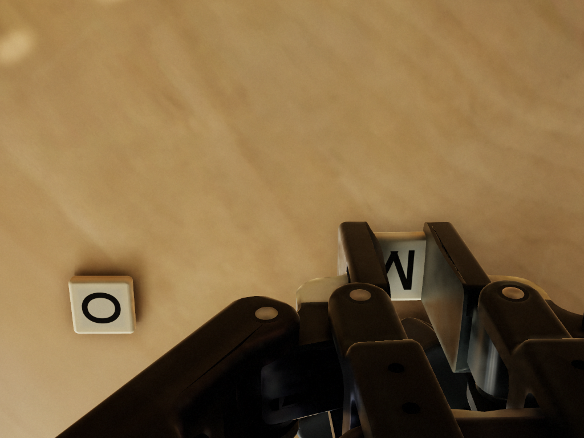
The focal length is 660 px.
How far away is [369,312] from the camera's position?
0.119 meters

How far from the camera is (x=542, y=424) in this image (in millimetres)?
95

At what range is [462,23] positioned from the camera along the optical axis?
17.7 cm

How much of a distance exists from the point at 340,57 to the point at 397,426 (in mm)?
118

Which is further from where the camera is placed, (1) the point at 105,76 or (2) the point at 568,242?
(2) the point at 568,242

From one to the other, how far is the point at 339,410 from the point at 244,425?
0.019 m

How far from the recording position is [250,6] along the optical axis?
173 mm

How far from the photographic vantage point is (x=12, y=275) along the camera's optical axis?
20.0cm

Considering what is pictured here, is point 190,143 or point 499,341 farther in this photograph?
point 190,143

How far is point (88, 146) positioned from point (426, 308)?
0.339 ft

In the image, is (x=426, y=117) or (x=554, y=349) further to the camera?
(x=426, y=117)

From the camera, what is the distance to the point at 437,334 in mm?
156

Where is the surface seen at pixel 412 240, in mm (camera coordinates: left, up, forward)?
(-31, -6, 166)

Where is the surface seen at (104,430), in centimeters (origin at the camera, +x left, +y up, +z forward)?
(2.6, -2.9, 9.0)

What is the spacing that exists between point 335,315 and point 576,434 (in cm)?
4.6

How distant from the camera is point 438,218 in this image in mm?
198

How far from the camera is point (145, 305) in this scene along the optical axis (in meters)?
0.205
